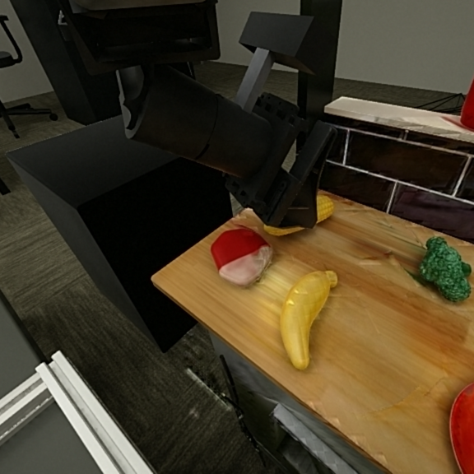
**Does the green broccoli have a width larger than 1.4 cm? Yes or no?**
Yes

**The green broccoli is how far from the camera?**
25.0 cm

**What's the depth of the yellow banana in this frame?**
22.3 cm

